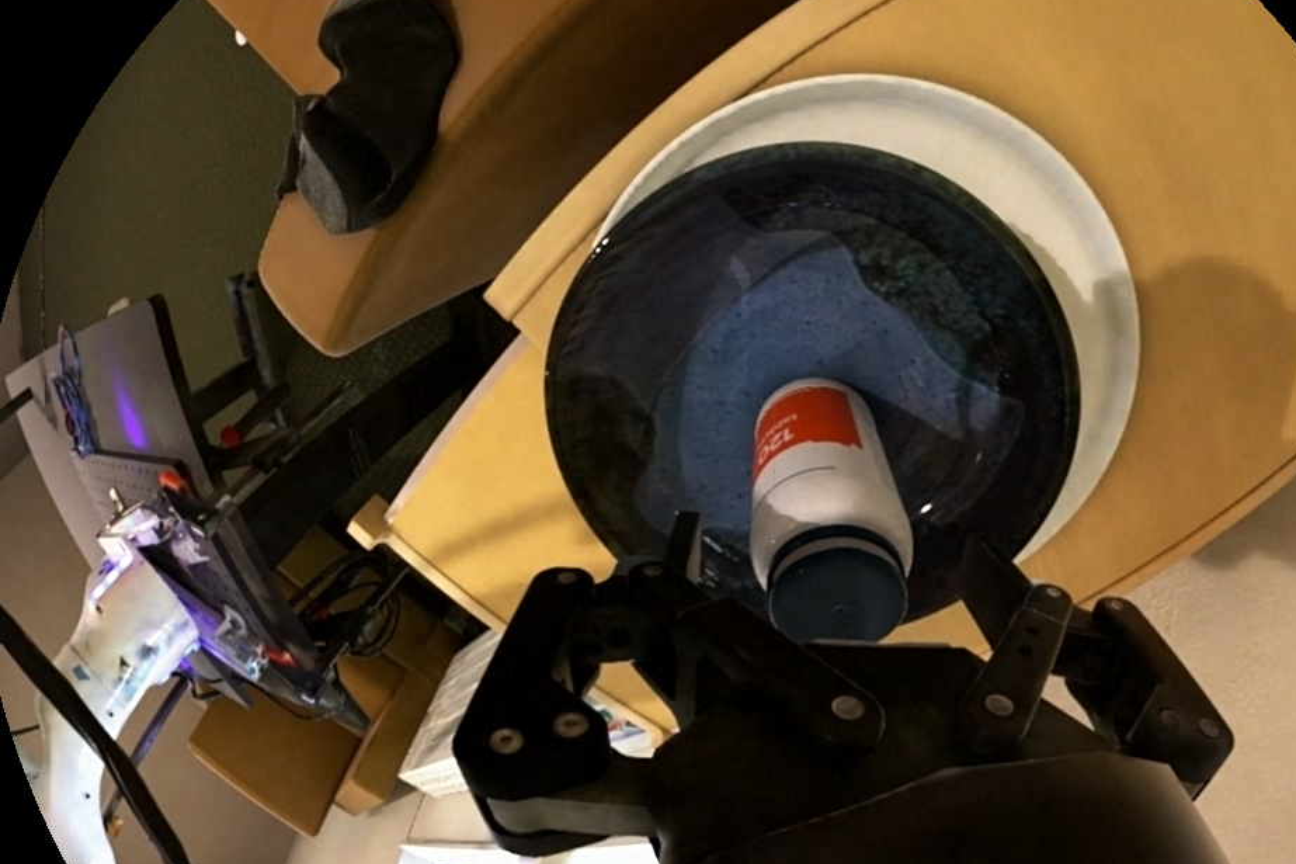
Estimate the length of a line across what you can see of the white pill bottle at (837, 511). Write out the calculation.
Actual size ≈ 4.6 cm
Edges: (752, 511), (903, 511)
Size in the image = 903 − 752 = 151 px
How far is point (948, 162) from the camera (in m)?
0.150
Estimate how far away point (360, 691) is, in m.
1.142
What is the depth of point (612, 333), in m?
0.179
